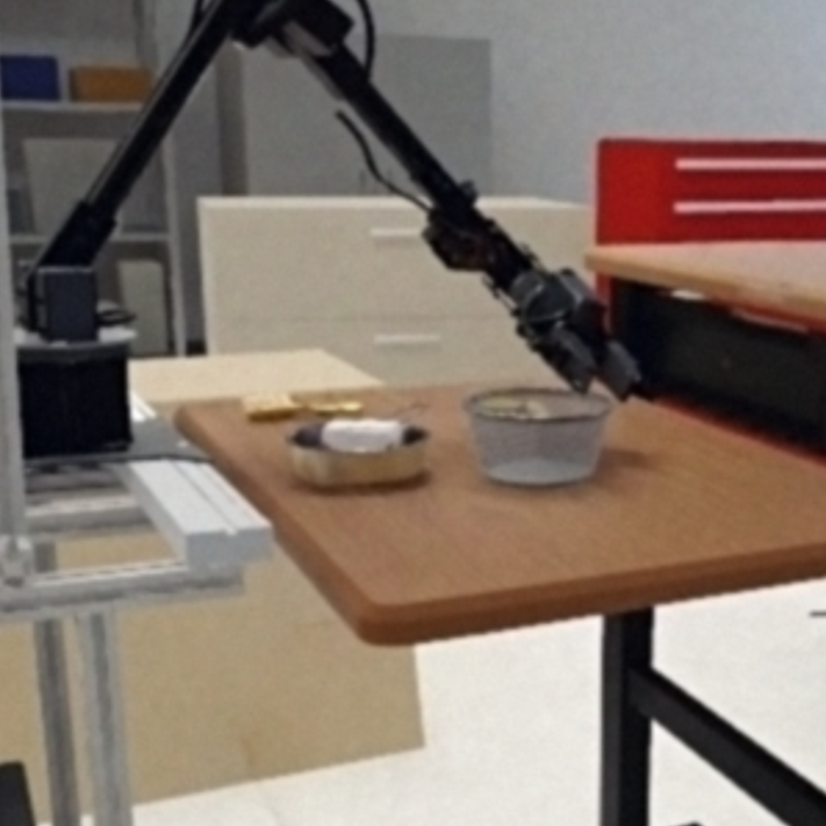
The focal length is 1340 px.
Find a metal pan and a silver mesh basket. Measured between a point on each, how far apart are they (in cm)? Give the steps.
Metal pan: at (336, 472), depth ≈ 93.7 cm
Silver mesh basket: at (558, 425), depth ≈ 92.8 cm
Gap in the image plane ≈ 15.9 cm
Depth gap = 93.7 - 92.8 = 0.9 cm
Distance = sqrt(gap in the image plane^2 + depth gap^2) = sqrt(15.9^2 + 0.9^2) = 15.9 cm
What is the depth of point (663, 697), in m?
1.330
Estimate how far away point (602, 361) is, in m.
1.029
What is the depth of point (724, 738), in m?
1.231
